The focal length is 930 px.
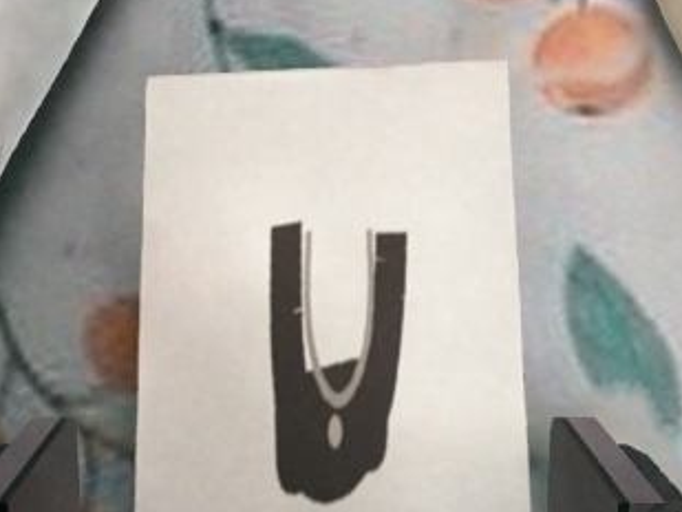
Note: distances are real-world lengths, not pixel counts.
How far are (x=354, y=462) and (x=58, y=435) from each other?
0.050 m

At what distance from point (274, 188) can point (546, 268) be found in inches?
3.25

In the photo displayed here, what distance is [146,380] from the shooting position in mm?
146

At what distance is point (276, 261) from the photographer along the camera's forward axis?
0.150 meters

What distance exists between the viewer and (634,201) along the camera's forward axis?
8.42 inches

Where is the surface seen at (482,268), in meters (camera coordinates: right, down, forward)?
(0.023, 0.002, 0.151)

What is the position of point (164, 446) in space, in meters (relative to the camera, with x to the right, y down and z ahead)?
(-0.028, 0.030, 0.145)

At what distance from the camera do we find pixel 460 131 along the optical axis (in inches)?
6.09

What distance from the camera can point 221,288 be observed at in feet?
0.490

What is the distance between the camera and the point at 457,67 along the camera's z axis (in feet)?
0.514

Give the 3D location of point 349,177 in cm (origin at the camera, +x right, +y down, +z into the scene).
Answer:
(0.1, -1.3, 15.3)

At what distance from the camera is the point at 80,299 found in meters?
0.207

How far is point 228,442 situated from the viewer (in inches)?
5.71

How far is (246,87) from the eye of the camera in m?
0.155

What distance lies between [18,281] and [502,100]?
0.116 m

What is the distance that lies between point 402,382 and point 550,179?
0.282ft
